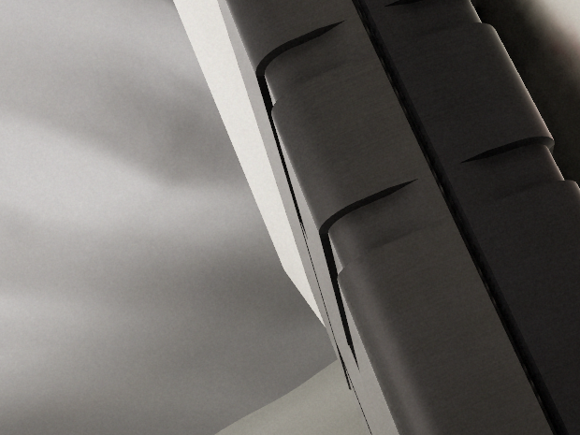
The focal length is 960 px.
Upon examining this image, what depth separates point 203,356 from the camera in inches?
70.41

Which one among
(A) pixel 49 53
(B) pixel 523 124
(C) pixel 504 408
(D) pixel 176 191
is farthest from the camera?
(D) pixel 176 191

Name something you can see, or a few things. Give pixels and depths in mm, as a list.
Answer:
- black carrying case [453,271]: 171 mm

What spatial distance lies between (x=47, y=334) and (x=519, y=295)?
1.309m

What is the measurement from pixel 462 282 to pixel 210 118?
109.7 cm

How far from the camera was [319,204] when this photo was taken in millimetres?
186

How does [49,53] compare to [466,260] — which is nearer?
[466,260]

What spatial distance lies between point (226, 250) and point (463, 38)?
4.471 feet

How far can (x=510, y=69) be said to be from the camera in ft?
0.628

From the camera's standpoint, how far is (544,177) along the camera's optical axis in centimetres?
18.0

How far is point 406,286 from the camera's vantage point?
0.565 feet

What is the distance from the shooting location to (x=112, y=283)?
140.6 centimetres

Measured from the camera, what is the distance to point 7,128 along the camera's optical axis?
3.461 ft

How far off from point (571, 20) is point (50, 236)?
1.127m

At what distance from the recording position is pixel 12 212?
1198 mm

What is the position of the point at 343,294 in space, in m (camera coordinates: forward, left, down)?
(0.181, -0.010, 0.015)

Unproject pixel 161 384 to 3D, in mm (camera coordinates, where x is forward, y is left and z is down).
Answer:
(1804, 237, 312)

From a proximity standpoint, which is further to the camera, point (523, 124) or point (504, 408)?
point (523, 124)
